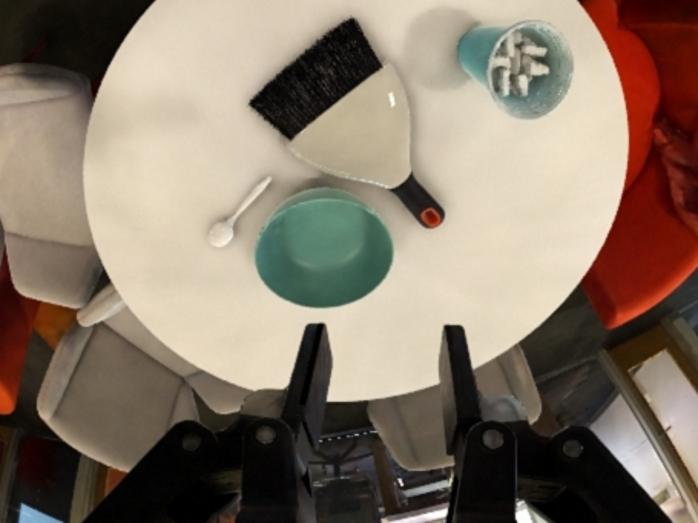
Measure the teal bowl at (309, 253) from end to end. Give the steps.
Actual span ≈ 17.1 cm
Opposite edges: (266, 287), (377, 213)
Span in the image = √((377 − 266)² + (287 − 213)²) = 133 px
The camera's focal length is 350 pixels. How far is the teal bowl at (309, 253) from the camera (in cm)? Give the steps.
Depth = focal length × actual span ÷ span in the image = 350 × 17.1 ÷ 133 = 45.0 cm
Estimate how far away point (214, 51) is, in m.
0.315
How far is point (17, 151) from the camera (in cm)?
48.8
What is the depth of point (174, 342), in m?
0.537
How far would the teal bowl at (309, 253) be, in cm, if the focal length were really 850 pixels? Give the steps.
Depth = focal length × actual span ÷ span in the image = 850 × 17.1 ÷ 133 = 109.3 cm
